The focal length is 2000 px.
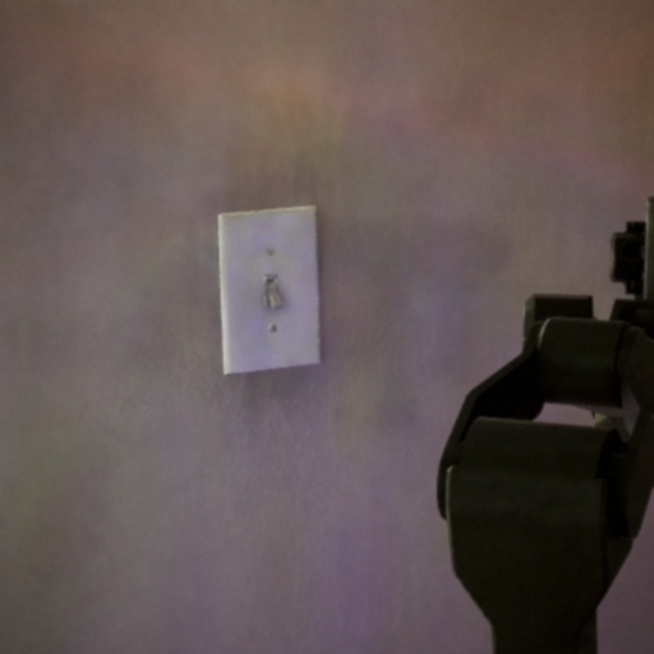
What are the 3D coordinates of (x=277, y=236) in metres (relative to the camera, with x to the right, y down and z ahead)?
(-0.038, -0.069, 1.534)

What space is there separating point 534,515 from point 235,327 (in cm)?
73.0

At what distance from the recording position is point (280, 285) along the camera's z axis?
1.544m

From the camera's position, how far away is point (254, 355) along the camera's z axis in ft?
5.067

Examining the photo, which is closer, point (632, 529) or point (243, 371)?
point (632, 529)

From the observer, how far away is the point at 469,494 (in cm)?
83.5

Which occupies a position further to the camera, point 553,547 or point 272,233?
point 272,233

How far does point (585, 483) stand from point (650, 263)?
33.6cm

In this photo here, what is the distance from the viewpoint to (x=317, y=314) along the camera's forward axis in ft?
5.113

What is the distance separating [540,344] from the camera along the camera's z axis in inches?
35.51

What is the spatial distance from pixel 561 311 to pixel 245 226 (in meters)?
0.361

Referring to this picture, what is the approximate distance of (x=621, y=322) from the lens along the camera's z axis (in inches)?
35.51

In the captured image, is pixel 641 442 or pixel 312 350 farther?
pixel 312 350

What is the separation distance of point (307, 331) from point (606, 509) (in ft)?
2.481

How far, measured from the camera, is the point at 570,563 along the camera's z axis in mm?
830

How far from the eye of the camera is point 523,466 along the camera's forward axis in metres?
0.828

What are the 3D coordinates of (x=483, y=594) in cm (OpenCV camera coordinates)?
(6.7, 11.4, 85.4)
